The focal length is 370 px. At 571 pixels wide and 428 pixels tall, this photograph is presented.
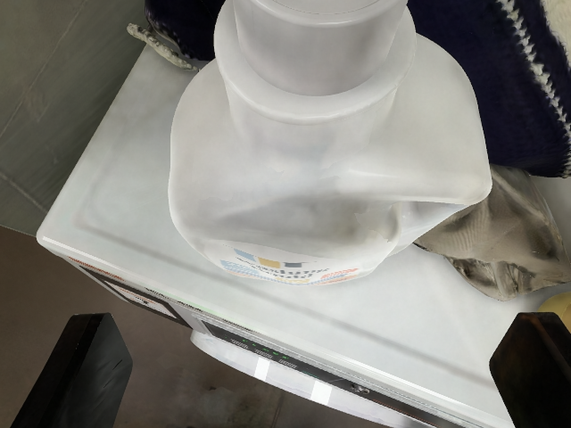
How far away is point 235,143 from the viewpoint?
0.144 m

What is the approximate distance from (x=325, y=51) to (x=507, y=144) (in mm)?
278

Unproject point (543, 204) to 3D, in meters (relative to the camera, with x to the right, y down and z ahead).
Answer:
(0.230, -0.008, 0.332)

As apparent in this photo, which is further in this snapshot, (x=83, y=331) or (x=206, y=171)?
(x=206, y=171)

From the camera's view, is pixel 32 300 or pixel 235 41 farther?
pixel 32 300

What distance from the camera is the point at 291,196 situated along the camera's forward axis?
139 mm

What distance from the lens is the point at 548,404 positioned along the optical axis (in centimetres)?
6.9

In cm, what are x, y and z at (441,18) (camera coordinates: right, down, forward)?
(12.1, -15.3, 29.1)

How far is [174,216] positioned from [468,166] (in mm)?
140

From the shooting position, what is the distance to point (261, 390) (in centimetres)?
137.2

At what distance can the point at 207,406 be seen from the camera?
135.6 cm

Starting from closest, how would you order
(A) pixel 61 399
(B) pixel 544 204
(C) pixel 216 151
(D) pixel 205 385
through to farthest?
(A) pixel 61 399, (C) pixel 216 151, (B) pixel 544 204, (D) pixel 205 385

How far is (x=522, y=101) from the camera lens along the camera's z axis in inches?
11.52

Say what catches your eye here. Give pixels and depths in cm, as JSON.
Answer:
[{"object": "white detergent bottle", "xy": [369, 176], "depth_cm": 13.4}]

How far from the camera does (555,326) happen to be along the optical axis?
73mm

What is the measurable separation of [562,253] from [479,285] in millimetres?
72

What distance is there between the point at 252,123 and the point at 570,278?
0.344m

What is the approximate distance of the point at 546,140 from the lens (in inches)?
11.76
